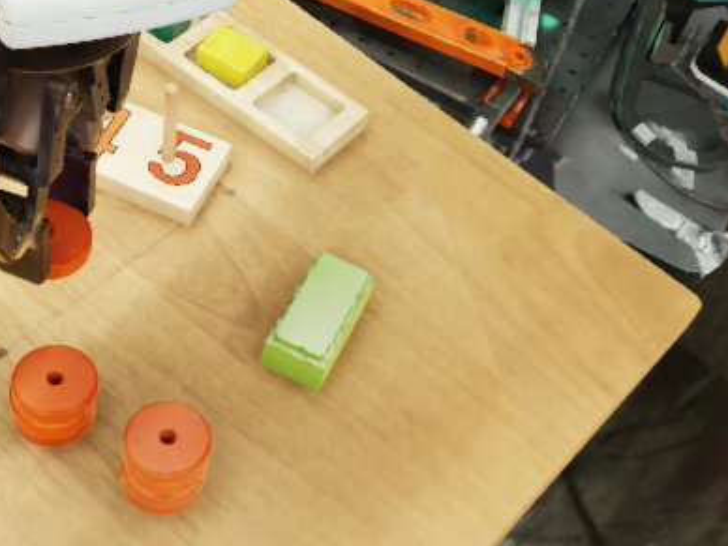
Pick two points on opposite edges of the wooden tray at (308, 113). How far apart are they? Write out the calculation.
Real span: about 11.5 cm
Edge pixels: (182, 33), (343, 146)
Apparent span = sqrt((343 - 182)^2 + (146 - 33)^2) = 197 px
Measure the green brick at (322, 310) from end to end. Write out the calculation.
Real span: about 6.5 cm
Edge pixels: (287, 375), (348, 262)
Apparent span = sqrt((348 - 287)^2 + (375 - 262)^2) = 128 px
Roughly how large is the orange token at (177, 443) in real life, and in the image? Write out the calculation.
Real span: about 3.7 cm
Edge pixels: (122, 443), (212, 443)
Apparent span = 212 - 122 = 90 px
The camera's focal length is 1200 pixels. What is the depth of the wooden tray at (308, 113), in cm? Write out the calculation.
Depth = focal length * real span / apparent span = 1200 * 11.5 / 197 = 70.1 cm
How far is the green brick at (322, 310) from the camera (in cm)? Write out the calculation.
Depth = focal length * real span / apparent span = 1200 * 6.5 / 128 = 60.9 cm
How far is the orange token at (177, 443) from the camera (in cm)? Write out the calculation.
Depth = focal length * real span / apparent span = 1200 * 3.7 / 90 = 49.3 cm
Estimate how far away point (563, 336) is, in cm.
62.9
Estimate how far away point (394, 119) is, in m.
0.70
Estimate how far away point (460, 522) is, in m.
0.55
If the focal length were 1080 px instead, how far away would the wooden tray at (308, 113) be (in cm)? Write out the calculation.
Depth = focal length * real span / apparent span = 1080 * 11.5 / 197 = 63.0 cm
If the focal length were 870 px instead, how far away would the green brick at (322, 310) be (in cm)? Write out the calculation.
Depth = focal length * real span / apparent span = 870 * 6.5 / 128 = 44.2 cm
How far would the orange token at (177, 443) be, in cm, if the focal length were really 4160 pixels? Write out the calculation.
Depth = focal length * real span / apparent span = 4160 * 3.7 / 90 = 171.0 cm
